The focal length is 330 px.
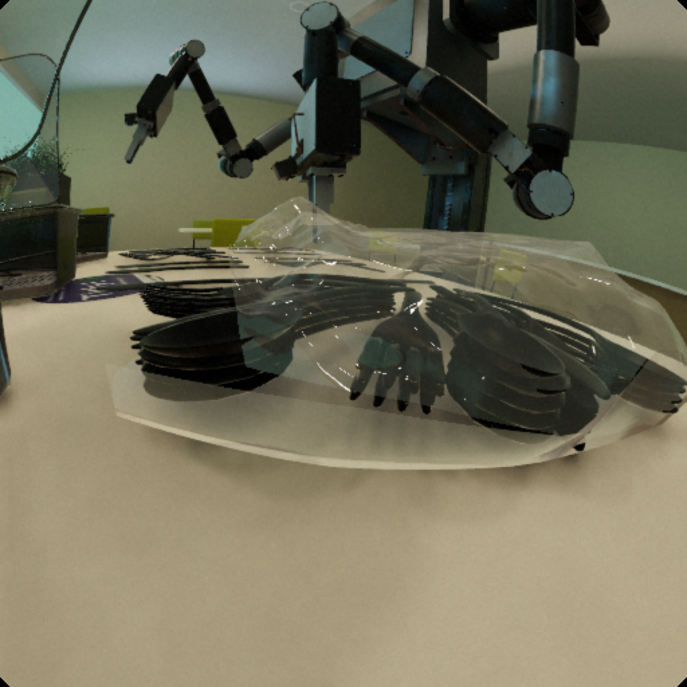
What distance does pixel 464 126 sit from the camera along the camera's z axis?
0.296m

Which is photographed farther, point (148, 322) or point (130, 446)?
point (148, 322)

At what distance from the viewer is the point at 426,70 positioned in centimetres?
28.0

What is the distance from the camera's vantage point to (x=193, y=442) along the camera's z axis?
69mm

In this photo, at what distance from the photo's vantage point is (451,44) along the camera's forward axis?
0.407m

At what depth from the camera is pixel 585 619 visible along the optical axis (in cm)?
3.0

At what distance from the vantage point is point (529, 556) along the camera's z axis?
45 mm

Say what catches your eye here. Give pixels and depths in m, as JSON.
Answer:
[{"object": "bagged spoon", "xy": [227, 337], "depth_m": 0.088}, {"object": "black knife", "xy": [203, 281], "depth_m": 0.241}]

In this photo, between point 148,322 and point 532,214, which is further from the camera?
point 532,214

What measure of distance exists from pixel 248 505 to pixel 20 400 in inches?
3.25

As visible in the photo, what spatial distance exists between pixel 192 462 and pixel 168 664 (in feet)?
0.143

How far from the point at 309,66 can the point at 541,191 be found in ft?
0.991

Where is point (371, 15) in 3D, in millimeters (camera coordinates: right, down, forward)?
(61, -725, 470)

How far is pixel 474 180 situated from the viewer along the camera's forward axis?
0.654m

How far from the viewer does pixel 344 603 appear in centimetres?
3.8

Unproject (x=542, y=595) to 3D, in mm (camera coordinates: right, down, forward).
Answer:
(33, 42, 36)

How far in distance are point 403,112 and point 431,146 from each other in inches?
5.42
